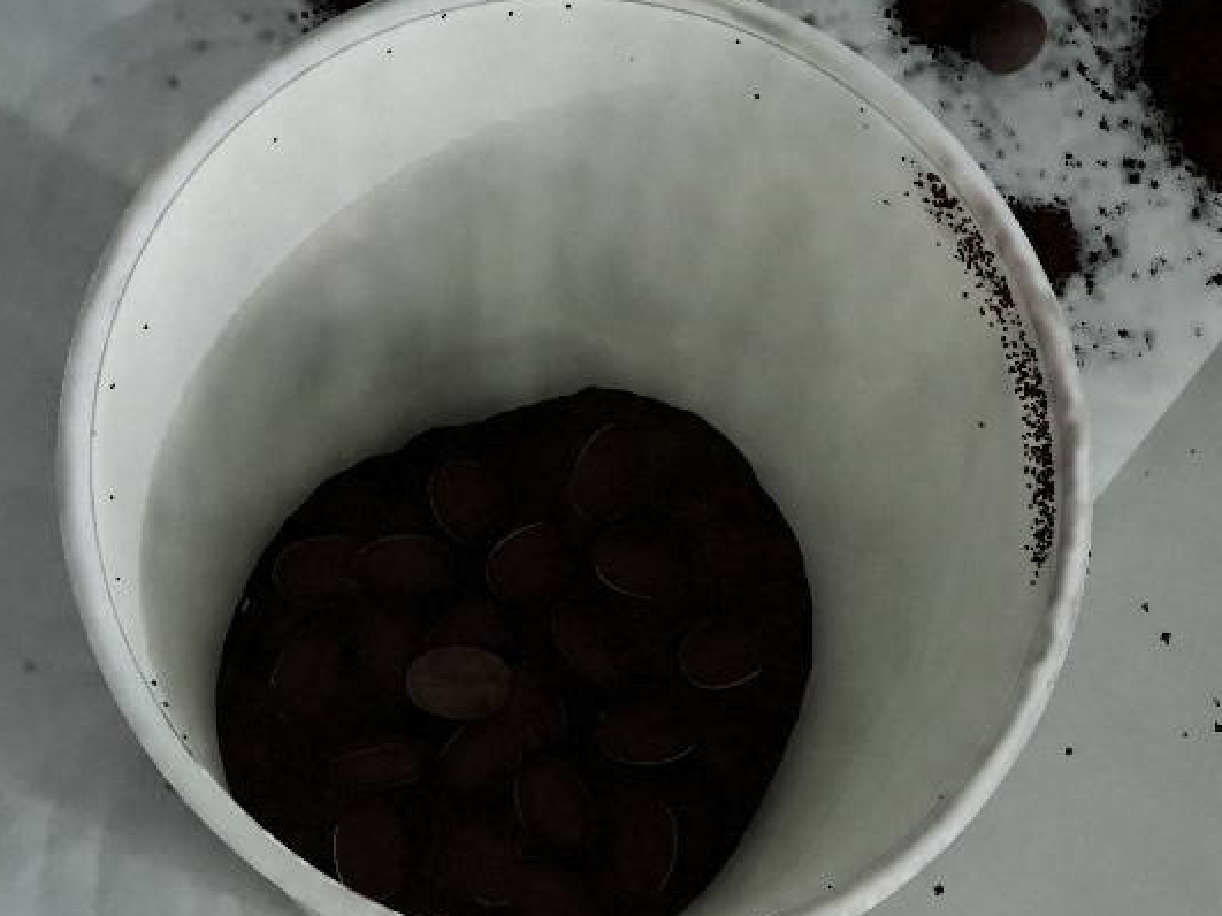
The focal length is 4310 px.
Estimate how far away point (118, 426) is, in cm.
37.7
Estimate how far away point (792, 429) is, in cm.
43.4
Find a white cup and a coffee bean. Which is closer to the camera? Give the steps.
White cup: at (822, 316), depth ≈ 41.1 cm
Coffee bean: at (1016, 31), depth ≈ 48.9 cm
Compare the depths: 41.1 < 48.9
Answer: white cup
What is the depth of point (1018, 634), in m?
0.37
